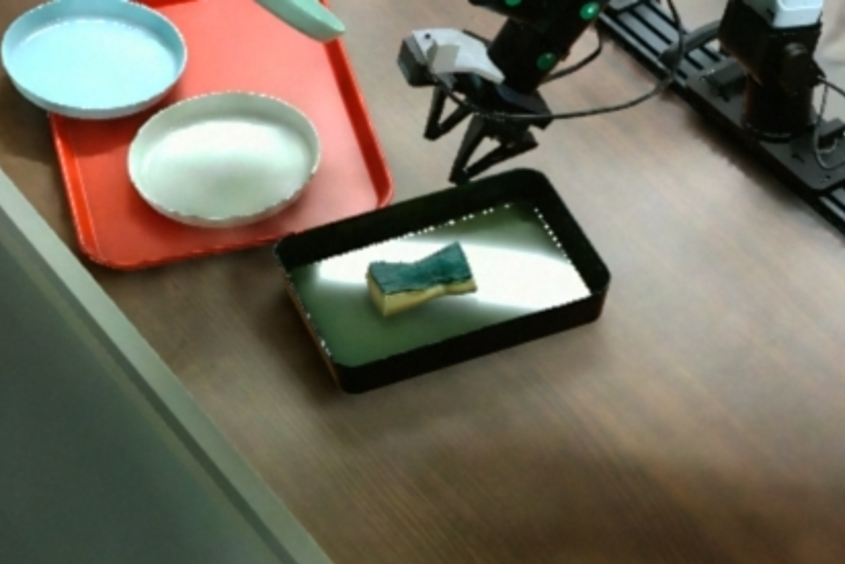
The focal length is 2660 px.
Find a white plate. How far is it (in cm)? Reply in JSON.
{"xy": [199, 179], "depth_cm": 254.1}
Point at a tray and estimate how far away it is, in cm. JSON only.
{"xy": [536, 294], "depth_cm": 238.6}
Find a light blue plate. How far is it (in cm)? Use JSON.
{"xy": [58, 42], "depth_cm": 268.3}
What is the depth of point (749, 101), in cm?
245.7
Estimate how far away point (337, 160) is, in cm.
254.6
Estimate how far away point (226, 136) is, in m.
2.580
